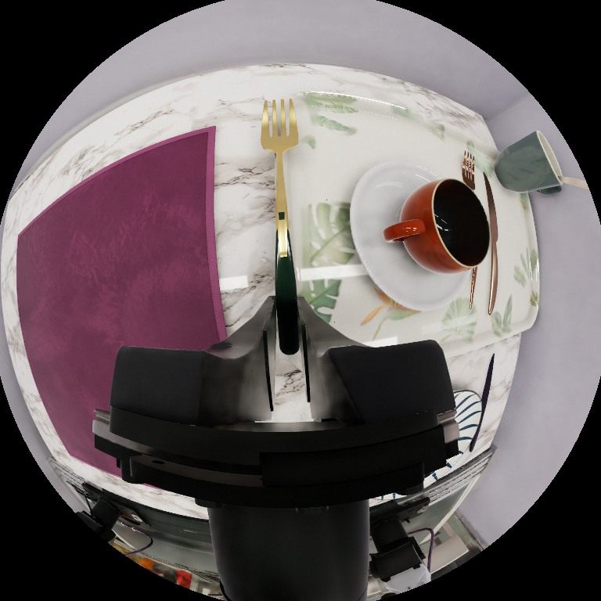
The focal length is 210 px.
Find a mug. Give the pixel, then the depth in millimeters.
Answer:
(502, 170), 176 millimeters

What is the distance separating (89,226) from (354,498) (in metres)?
0.32

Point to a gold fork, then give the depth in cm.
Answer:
(283, 260), 14.4 cm

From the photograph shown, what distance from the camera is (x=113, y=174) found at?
0.15m

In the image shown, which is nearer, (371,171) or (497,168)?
(371,171)

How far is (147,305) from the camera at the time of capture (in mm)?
175

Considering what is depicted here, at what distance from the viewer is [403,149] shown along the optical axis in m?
0.18

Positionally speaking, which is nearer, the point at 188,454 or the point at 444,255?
the point at 188,454

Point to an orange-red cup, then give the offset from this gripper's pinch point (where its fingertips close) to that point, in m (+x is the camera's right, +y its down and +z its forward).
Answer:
(429, 228), offset (0.102, -0.046, -0.012)

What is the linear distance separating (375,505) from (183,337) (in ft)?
1.33

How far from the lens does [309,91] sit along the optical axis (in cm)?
15.3

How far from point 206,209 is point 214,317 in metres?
0.10

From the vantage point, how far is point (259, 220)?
18.2cm

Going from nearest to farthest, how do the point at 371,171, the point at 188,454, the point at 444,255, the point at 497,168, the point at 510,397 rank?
the point at 188,454
the point at 444,255
the point at 371,171
the point at 497,168
the point at 510,397

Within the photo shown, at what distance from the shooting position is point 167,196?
16.8 cm

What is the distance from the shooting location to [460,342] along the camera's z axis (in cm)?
20.3

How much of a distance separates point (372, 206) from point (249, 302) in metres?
0.14

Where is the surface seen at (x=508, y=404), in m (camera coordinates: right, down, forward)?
(0.452, 0.226, 0.265)

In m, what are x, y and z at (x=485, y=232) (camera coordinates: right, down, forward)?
(0.164, -0.061, 0.132)

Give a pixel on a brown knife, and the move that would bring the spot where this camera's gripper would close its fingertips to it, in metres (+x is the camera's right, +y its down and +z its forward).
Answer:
(494, 270), offset (0.274, -0.035, 0.064)

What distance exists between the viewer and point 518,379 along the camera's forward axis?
0.25 metres
